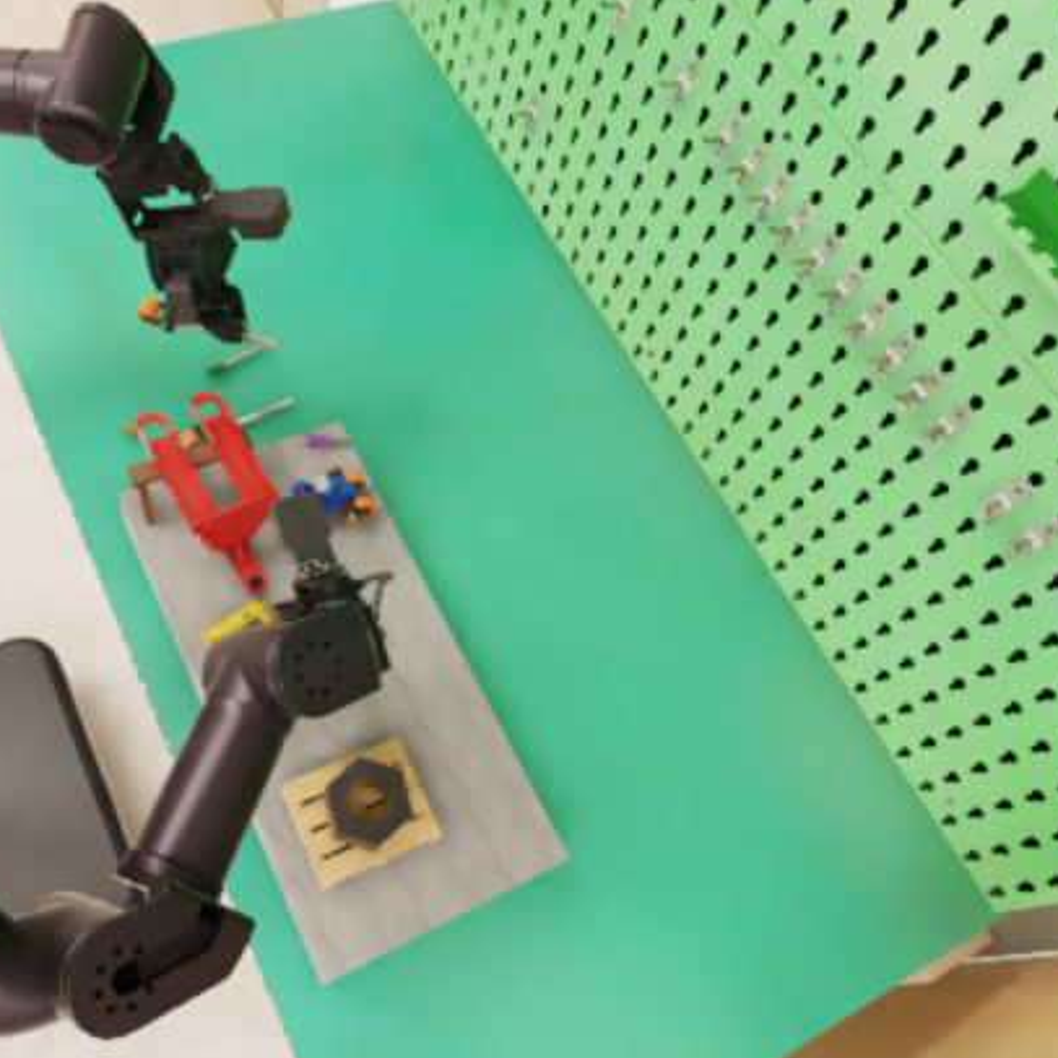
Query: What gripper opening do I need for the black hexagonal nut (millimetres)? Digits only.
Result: 103
